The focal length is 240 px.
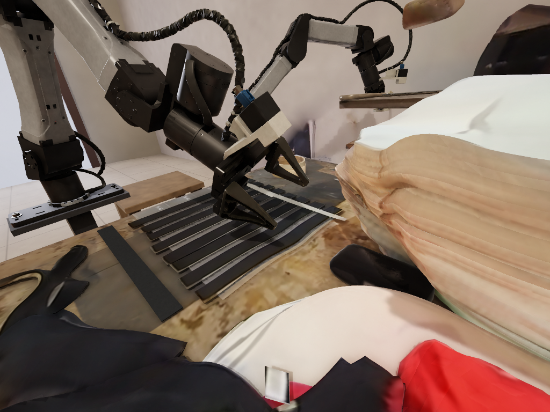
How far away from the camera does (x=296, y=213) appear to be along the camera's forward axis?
0.448 metres

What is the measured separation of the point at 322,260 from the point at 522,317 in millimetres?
208

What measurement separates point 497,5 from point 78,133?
4.373 ft

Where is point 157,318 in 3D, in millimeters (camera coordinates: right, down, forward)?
(-131, 125, 269)

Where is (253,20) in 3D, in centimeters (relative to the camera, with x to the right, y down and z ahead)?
(-13.6, -116.2, 151.2)

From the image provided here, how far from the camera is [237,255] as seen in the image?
35.2 centimetres

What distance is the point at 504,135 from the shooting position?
0.765 ft

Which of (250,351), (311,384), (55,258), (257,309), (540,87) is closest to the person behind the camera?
(311,384)

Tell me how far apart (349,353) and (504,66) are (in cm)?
103.8

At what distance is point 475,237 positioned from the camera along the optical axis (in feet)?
0.475

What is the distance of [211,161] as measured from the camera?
32.1 centimetres

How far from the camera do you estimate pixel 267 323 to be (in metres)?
0.230

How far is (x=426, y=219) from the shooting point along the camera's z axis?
0.164 m

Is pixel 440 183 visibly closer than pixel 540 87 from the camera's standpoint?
Yes

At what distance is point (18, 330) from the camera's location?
24.3 centimetres

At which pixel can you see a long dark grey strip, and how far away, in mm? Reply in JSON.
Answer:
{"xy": [146, 278], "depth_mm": 323}

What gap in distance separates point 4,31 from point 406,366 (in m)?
0.620

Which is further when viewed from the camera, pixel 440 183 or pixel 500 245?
pixel 440 183
